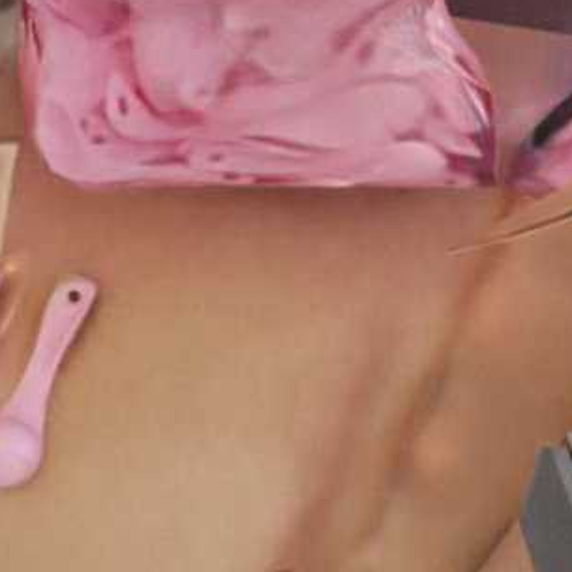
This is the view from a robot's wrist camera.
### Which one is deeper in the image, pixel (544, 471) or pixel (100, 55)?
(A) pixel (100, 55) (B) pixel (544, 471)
A

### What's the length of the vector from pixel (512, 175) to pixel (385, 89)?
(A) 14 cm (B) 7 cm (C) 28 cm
B

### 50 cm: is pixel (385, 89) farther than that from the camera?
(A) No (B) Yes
A

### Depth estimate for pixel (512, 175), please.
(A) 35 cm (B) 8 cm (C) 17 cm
A

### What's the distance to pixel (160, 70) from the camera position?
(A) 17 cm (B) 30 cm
B

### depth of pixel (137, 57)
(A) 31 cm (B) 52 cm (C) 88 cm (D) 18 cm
A

